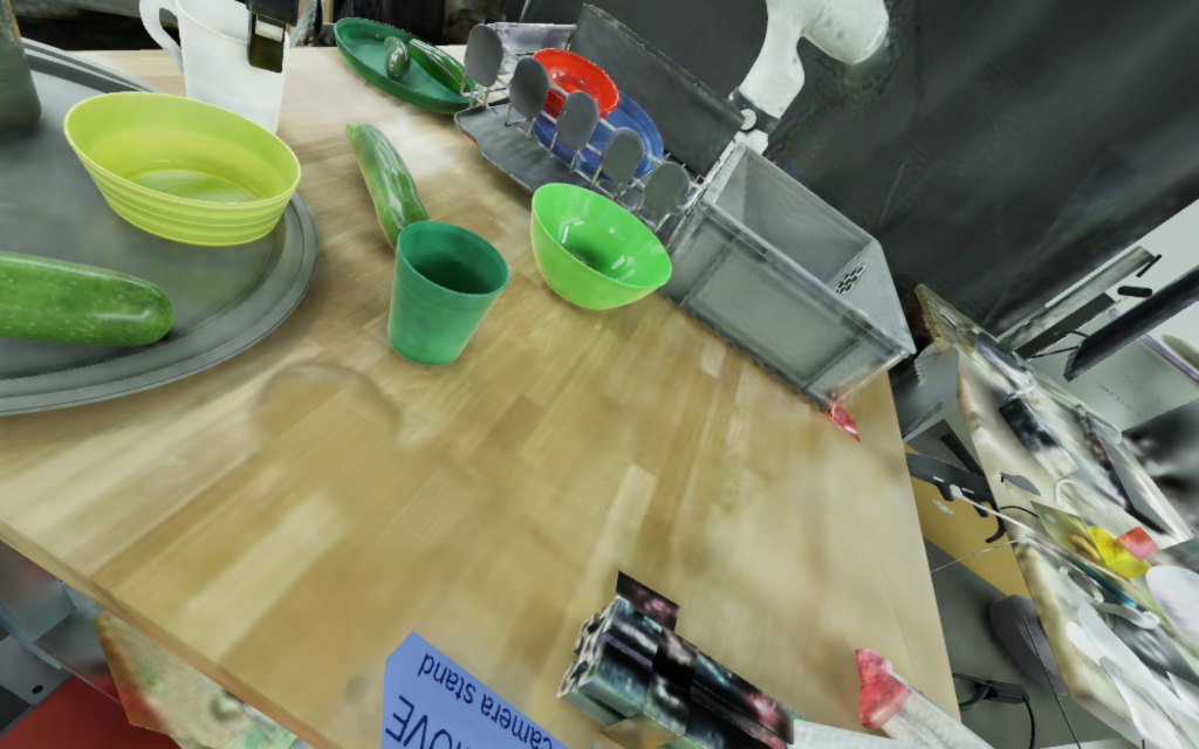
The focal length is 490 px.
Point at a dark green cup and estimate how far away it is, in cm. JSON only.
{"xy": [432, 295], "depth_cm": 31.1}
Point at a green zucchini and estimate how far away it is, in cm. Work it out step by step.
Pixel: (91, 297)
Opposite edges: (81, 345), (89, 265)
Apparent size = sqrt((89 - 81)^2 + (345 - 265)^2) = 80 px
True size: about 4.0 cm
Distance from the camera = focal length * true size / apparent size = 490 * 4.0 / 80 = 24.5 cm
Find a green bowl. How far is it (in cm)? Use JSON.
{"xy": [619, 275], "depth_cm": 56.2}
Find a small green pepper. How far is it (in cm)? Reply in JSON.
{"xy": [395, 62], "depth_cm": 61.2}
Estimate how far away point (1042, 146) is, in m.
1.23
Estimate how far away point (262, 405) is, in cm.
29.2
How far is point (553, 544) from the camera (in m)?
0.32
